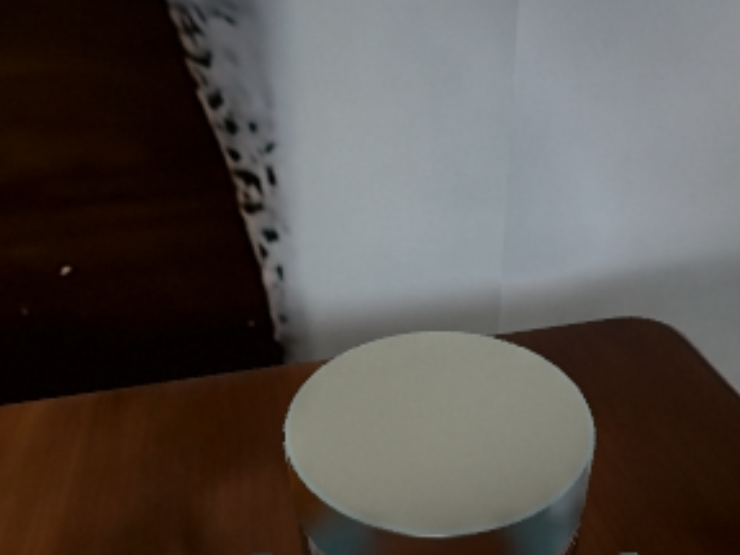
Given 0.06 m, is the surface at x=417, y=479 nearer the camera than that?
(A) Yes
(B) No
(B) No
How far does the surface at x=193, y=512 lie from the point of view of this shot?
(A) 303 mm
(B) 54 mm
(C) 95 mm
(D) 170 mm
(A) 303 mm
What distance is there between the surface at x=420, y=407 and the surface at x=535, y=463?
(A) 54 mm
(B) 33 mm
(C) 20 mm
(B) 33 mm
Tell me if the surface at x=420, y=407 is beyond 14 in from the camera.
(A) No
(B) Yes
(A) No
